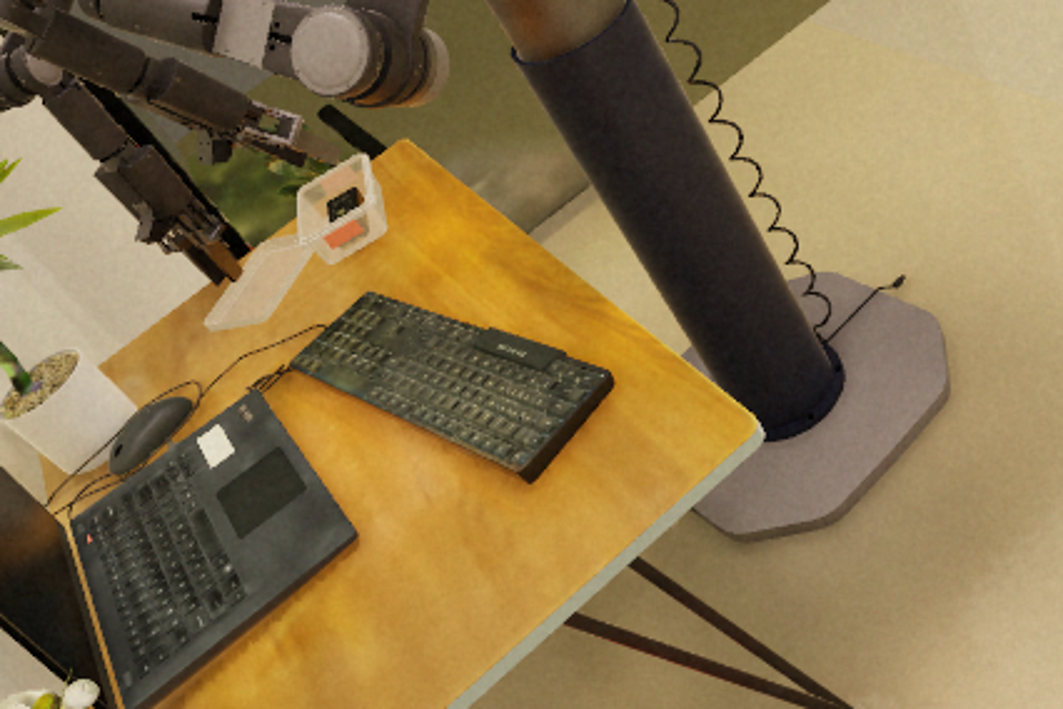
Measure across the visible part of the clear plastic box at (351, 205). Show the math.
Real size ≈ 12.9 cm
Edge pixels: (299, 236), (381, 188)
Size in pixels = √((381 - 299)² + (236 - 188)²) = 95 px
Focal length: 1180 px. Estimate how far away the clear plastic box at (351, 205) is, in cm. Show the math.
Distance = focal length · real size / size in pixels = 1180 · 12.9 / 95 = 160.2 cm
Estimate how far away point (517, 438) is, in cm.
103.2
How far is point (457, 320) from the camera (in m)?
1.231
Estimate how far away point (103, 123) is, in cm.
138.6
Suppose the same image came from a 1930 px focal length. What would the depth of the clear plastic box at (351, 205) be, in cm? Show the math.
Distance = focal length · real size / size in pixels = 1930 · 12.9 / 95 = 262.1 cm
